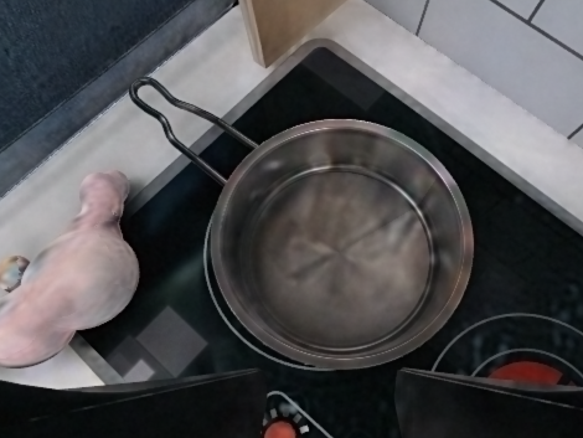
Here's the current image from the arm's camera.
You're looking through the wrist camera. How would you move to aim straight at the pink plush toy? -> Left 9.4 centimeters; up 1.2 centimeters
Pick whichever of the spot at (x=27, y=369) and the silver pot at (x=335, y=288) is closer to the fingertips. -> The silver pot
How far is it from the fingertips to the spot at (x=402, y=236)? -> 8.2 centimeters
Tell me how much farther the gripper must advance to line up with the pink plush toy. -> 3.1 centimeters
